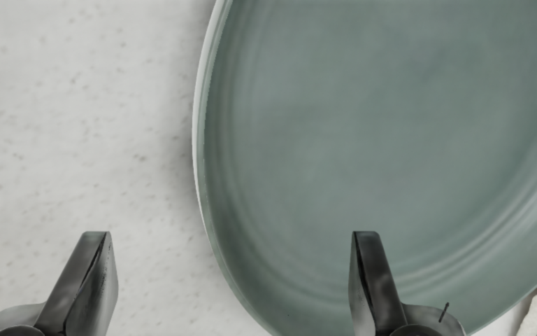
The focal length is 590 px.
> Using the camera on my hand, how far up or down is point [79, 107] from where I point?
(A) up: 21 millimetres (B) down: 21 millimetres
A
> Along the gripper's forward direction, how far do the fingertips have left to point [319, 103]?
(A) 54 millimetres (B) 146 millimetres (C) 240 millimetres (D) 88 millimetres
D
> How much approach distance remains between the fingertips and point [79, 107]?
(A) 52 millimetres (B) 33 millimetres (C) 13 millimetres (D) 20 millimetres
A
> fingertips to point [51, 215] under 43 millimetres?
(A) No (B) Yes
A
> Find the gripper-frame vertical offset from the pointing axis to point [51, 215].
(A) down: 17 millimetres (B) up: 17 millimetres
A
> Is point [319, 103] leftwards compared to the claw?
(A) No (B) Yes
A
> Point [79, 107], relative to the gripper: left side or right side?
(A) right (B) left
B
